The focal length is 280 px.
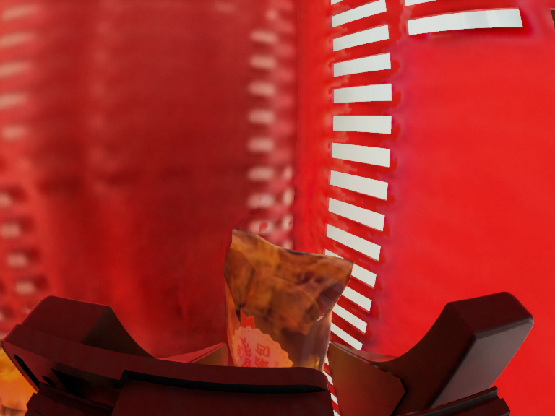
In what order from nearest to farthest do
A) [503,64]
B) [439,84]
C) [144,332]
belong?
1. [503,64]
2. [439,84]
3. [144,332]

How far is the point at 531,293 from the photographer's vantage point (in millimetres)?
66

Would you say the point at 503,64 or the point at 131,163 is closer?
the point at 503,64

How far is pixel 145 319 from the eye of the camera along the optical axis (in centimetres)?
13.3

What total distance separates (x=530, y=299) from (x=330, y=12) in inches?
6.31

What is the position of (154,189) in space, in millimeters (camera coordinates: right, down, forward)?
(-58, -9, 124)

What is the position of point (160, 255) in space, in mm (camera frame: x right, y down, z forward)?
(-59, 24, 131)

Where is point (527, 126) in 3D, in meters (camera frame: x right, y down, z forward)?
(0.081, -0.027, 0.064)

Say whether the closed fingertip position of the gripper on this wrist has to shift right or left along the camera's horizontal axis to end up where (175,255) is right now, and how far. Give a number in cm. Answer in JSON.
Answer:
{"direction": "left", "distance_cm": 5.2}

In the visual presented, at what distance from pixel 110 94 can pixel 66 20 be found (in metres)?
0.05

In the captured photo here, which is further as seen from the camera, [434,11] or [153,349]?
[153,349]

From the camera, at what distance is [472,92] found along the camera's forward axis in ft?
0.25

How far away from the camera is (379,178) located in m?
0.12

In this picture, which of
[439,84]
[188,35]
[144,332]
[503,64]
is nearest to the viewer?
[503,64]

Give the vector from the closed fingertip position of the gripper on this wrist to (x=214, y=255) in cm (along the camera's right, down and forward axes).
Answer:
(-3.3, -5.4, 0.2)

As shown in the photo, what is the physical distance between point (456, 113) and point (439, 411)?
9.4 cm

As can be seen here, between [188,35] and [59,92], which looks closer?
[59,92]

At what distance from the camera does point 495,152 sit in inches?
2.95

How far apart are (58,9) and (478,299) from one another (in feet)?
0.60

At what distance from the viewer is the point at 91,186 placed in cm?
10.8

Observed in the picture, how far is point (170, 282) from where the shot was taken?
13.7 centimetres

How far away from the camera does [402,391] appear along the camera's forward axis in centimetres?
5.7

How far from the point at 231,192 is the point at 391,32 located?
10.9 cm

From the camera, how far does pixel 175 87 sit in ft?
0.39

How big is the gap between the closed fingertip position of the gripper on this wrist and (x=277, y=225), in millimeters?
71

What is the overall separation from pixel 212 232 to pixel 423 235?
0.10 metres
